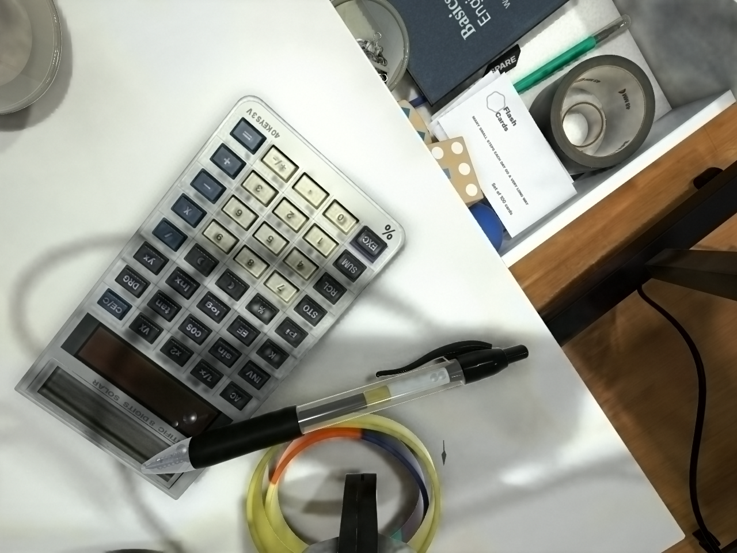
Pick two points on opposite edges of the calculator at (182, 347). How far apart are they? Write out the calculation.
Actual span ≈ 13.3 cm
Endpoints: (103, 450), (329, 160)
Span in pixels = √((329 - 103)² + (450 - 160)²) = 368 px
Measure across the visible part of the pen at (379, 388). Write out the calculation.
Actual span ≈ 14.1 cm
Endpoints: (141, 465), (520, 344)
Span in pixels = √((520 - 141)² + (465 - 344)²) = 398 px
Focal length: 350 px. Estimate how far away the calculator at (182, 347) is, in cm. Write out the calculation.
Distance from the camera = focal length × actual span / span in pixels = 350 × 13.3 / 368 = 12.6 cm
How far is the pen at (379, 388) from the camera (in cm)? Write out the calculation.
Distance from the camera = focal length × actual span / span in pixels = 350 × 14.1 / 398 = 12.4 cm
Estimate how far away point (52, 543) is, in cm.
14.8
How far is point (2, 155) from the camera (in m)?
0.122
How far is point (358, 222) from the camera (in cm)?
11.8
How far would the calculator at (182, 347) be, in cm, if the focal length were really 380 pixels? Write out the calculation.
Distance from the camera = focal length × actual span / span in pixels = 380 × 13.3 / 368 = 13.7 cm
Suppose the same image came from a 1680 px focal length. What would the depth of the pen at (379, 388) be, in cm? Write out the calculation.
Distance from the camera = focal length × actual span / span in pixels = 1680 × 14.1 / 398 = 59.5 cm
